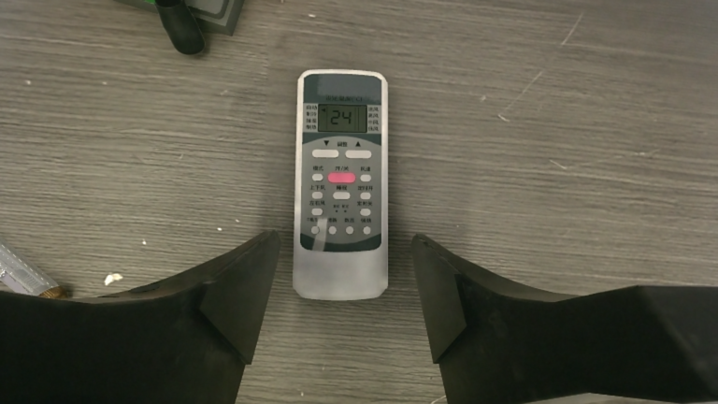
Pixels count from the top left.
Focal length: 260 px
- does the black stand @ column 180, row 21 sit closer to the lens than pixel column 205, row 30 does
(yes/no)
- Yes
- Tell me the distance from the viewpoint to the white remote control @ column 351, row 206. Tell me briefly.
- Estimated at 14.7 centimeters.
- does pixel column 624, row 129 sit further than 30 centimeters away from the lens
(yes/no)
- No
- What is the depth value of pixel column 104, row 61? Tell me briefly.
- 16.3 centimeters from the camera.
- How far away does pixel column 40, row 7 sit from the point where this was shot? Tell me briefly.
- 16.3 centimeters, roughly.
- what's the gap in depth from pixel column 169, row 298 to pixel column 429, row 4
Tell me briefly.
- Pixel column 429, row 4 is 11.2 centimeters farther back.
